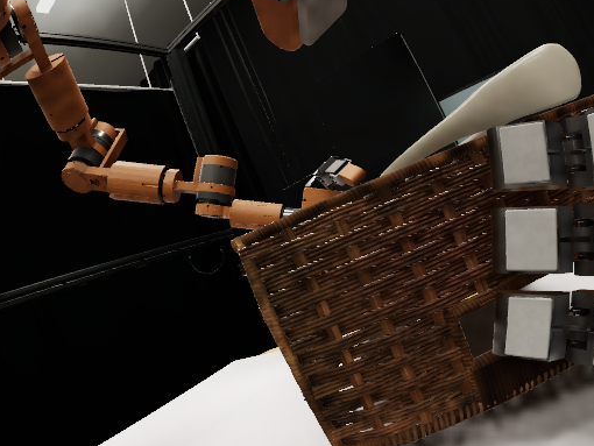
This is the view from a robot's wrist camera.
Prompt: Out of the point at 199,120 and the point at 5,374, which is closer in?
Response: the point at 5,374

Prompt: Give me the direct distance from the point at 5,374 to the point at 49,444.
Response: 26.7 cm

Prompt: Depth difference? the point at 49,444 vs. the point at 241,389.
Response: 44.1 cm

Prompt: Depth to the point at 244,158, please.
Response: 162.7 cm

